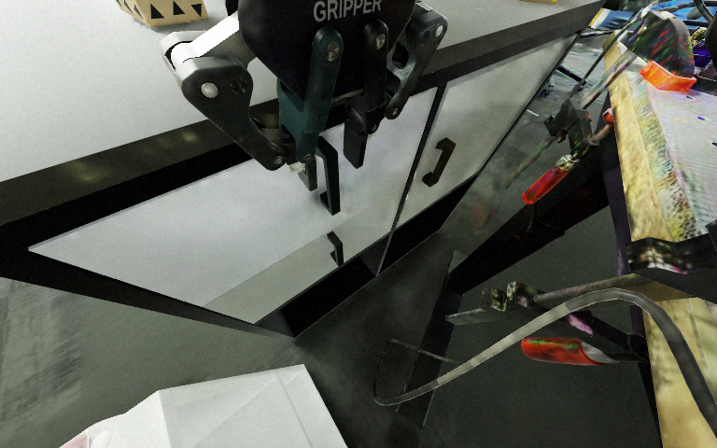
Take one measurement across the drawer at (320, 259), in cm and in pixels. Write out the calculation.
Real size ≈ 34.1 cm
Opposite edges: (227, 315), (395, 215)
Apparent size = √((395 − 227)² + (315 − 215)²) = 196 px
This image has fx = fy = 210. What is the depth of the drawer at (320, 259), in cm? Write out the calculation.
Distance = focal length × real size / apparent size = 210 × 34.1 / 196 = 36.5 cm
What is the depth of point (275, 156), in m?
0.115
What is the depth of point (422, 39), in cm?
11.6
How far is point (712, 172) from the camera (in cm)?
13.5
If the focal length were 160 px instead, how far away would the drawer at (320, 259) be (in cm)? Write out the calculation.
Distance = focal length × real size / apparent size = 160 × 34.1 / 196 = 27.8 cm
